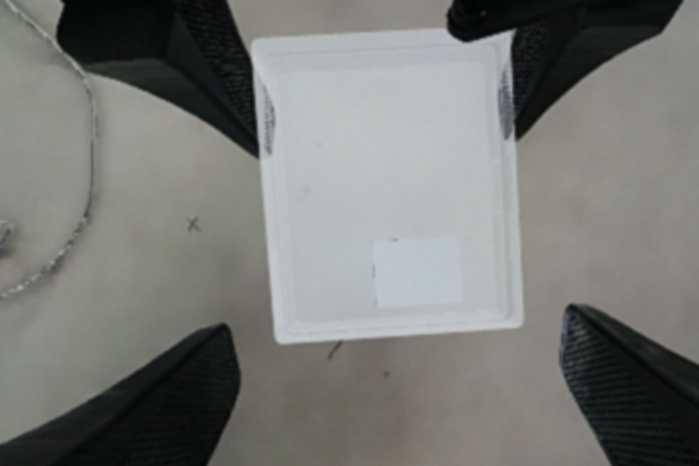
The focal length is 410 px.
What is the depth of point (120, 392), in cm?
8.3
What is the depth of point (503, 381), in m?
0.233
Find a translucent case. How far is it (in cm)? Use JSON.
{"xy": [371, 124], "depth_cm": 14.2}
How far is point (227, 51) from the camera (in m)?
0.126
